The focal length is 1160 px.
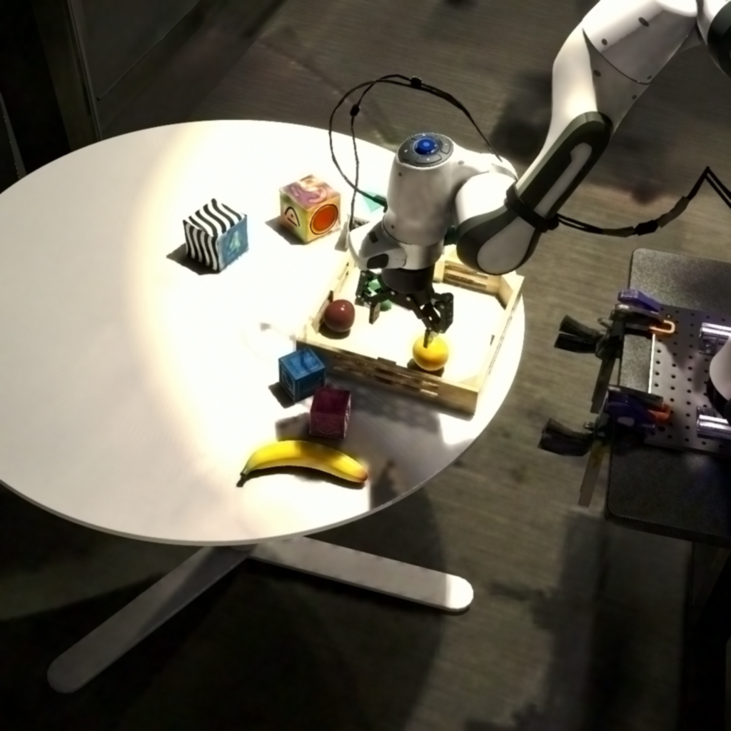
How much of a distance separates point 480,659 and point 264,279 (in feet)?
2.970

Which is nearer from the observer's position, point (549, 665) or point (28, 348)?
point (28, 348)

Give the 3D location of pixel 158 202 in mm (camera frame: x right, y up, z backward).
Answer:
(-378, 297, -2108)

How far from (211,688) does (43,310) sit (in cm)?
83.1

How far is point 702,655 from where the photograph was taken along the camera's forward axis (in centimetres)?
223.7

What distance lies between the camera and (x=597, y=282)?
10.155 ft

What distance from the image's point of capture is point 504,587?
2.433 metres

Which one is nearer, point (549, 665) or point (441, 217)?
point (441, 217)

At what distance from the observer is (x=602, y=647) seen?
2345mm

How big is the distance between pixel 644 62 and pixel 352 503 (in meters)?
0.725

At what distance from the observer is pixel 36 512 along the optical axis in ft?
8.269

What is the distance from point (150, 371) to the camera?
182.3 cm

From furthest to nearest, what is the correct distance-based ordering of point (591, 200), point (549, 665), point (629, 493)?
point (591, 200), point (549, 665), point (629, 493)

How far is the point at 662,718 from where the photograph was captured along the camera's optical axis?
2.244 meters

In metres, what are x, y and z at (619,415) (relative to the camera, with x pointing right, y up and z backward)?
(0.381, -0.075, -1.730)

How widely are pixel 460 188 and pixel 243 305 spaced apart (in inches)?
22.03

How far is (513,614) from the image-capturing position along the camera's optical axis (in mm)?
2389
